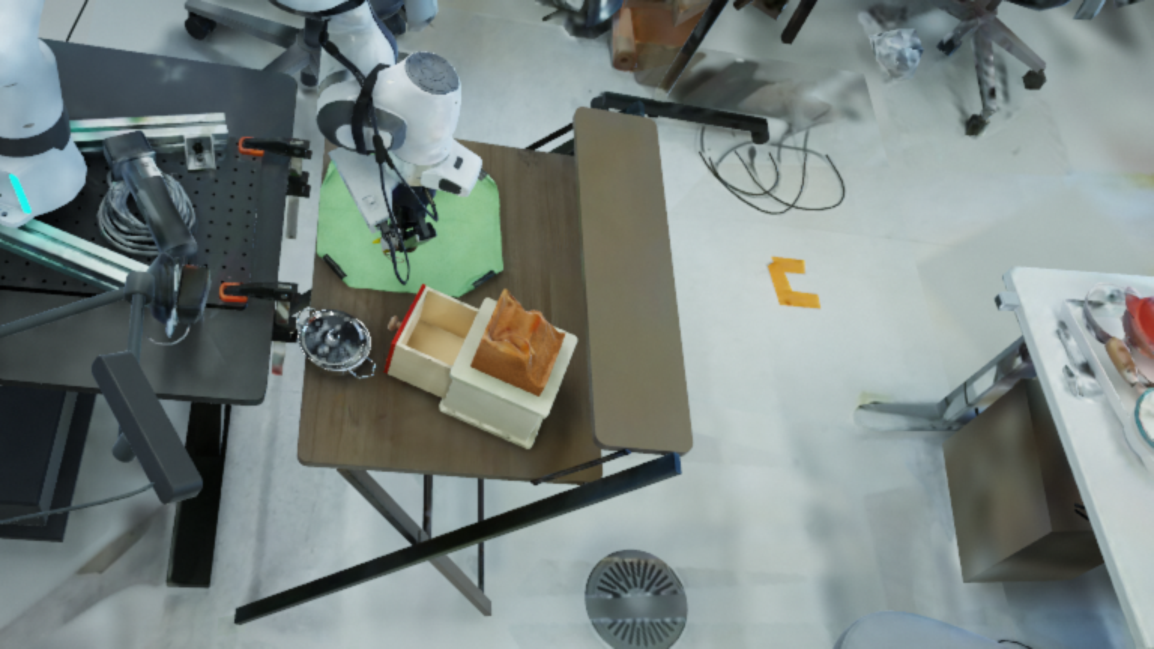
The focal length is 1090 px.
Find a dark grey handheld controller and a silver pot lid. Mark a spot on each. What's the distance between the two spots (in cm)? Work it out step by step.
Dark grey handheld controller: at (173, 203), depth: about 151.6 cm
Silver pot lid: at (338, 343), depth: about 159.1 cm
Gap in the image plane: about 29.0 cm
Depth gap = 159.1 - 151.6 = 7.5 cm
Straight-line distance = sqrt(gap in the image plane^2 + depth gap^2) = sqrt(29.0^2 + 7.5^2) = 30.0 cm
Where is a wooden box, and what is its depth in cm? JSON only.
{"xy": [425, 341], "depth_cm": 165.4}
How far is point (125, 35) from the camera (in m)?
2.697
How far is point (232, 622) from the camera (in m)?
2.066
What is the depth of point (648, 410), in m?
1.567
